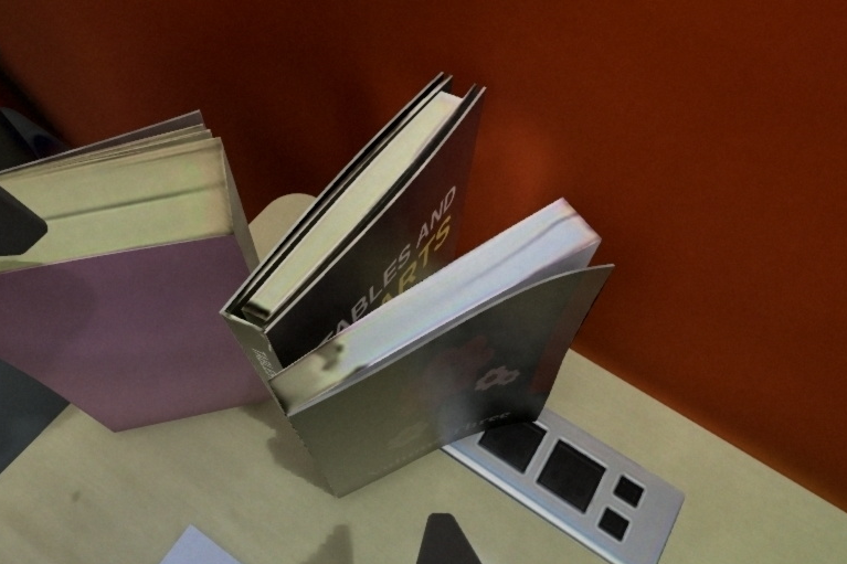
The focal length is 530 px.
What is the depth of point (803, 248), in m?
0.242
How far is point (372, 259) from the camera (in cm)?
22.1
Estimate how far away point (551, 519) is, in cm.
35.3
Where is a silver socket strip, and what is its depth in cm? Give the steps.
Pixel: (549, 457)
Edge pixels: (542, 519), (597, 438)
Size in pixels = sqrt((597 - 542)^2 + (519 - 438)^2) = 98 px
Real size: about 7.0 cm
Distance from the camera = focal length * real size / size in pixels = 530 * 7.0 / 98 = 37.9 cm
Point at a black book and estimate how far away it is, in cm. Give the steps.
Pixel: (528, 291)
Edge pixels: (310, 453), (613, 268)
Size in pixels = sqrt((613 - 310)^2 + (453 - 268)^2) = 355 px
Real size: about 15.0 cm
Distance from the camera = focal length * real size / size in pixels = 530 * 15.0 / 355 = 22.4 cm
